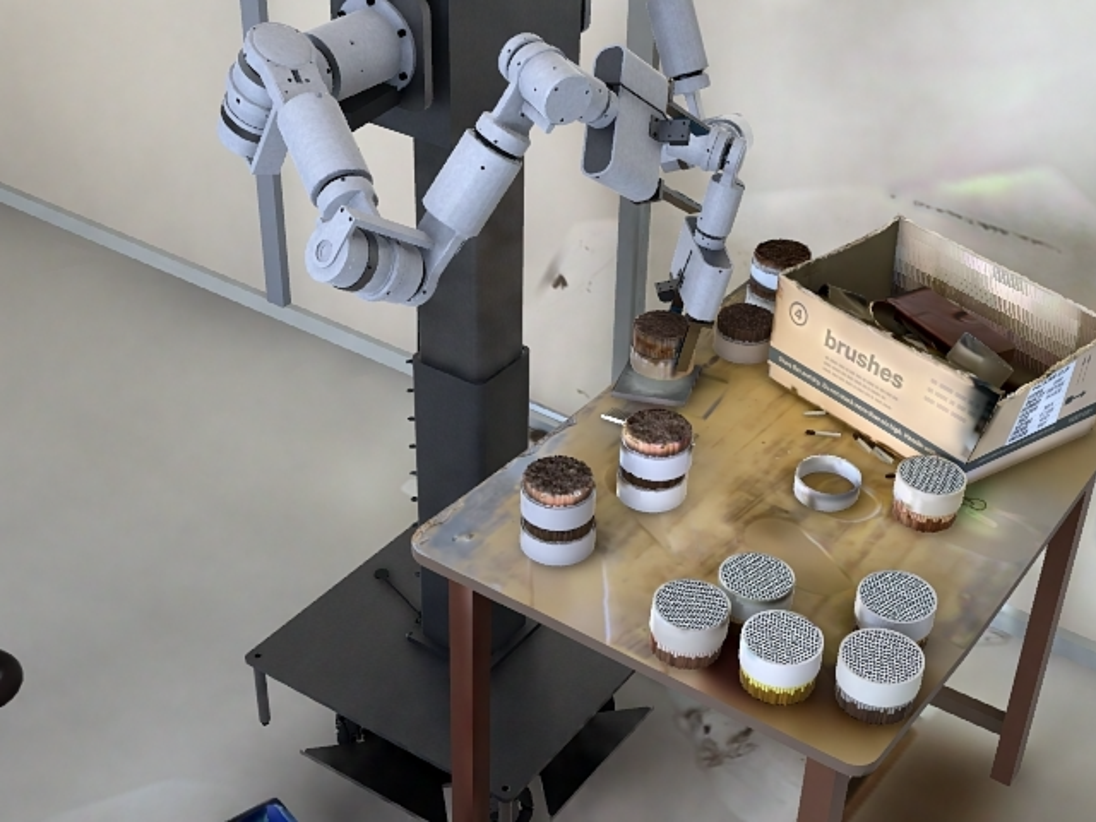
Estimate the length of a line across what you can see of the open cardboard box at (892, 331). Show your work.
Real size ≈ 52.1 cm
Edge pixels: (777, 274), (1090, 431)
Size in the image = √((1090 − 777)² + (431 − 274)²) = 350 px
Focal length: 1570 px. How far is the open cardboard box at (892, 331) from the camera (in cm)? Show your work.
Depth = focal length × real size ÷ size in the image = 1570 × 52.1 ÷ 350 = 233.7 cm
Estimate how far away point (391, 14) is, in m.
1.99
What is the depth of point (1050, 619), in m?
2.74
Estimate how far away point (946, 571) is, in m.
2.07
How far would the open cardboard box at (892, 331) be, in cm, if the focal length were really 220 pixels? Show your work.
Depth = focal length × real size ÷ size in the image = 220 × 52.1 ÷ 350 = 32.7 cm
